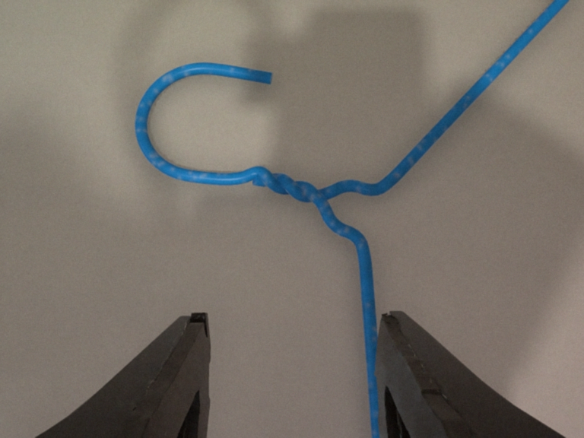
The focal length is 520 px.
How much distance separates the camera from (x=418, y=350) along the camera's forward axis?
0.08 meters

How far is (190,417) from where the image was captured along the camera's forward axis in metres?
0.09

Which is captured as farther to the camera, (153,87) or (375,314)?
(153,87)

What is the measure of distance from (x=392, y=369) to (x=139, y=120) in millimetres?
131

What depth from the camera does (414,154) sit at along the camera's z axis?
173 mm

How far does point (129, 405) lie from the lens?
6.3cm

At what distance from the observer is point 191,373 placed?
8.1 centimetres

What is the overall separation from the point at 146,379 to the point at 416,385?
3.6 cm

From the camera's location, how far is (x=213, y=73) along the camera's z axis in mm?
184

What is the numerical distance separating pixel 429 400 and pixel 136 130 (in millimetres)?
144

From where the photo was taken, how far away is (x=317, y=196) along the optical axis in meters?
0.17

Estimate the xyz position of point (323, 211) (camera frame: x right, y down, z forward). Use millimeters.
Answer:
(10, -3, 168)

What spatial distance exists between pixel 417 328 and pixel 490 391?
0.02m

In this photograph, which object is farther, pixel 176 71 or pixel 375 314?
pixel 176 71

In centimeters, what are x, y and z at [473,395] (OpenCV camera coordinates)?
(2.2, 2.2, 6.3)

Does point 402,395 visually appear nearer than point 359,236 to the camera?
Yes

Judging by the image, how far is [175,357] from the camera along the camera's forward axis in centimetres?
7.8
